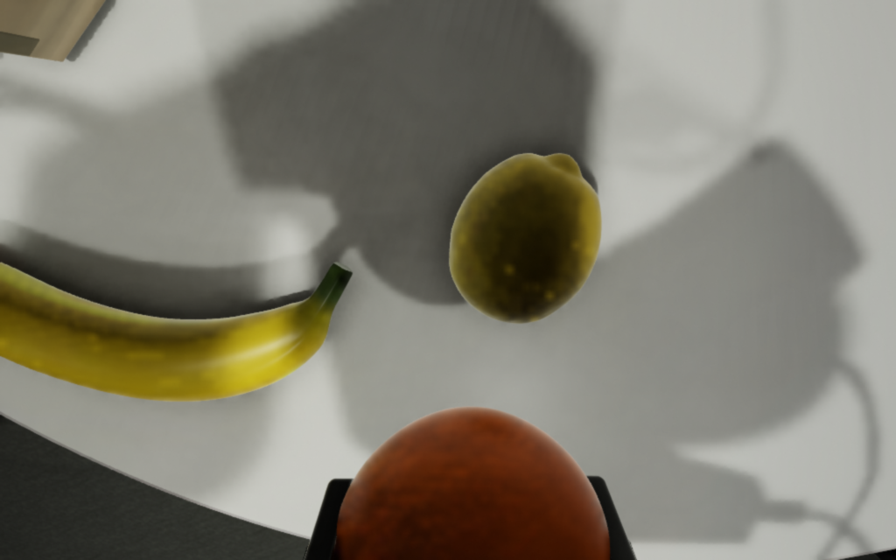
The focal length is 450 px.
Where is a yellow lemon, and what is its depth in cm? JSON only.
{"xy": [503, 241], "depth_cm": 14.1}
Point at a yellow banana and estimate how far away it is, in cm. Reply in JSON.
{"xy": [227, 352], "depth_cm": 18.1}
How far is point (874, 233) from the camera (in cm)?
18.9
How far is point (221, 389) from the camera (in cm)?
18.6
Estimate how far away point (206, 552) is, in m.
1.272
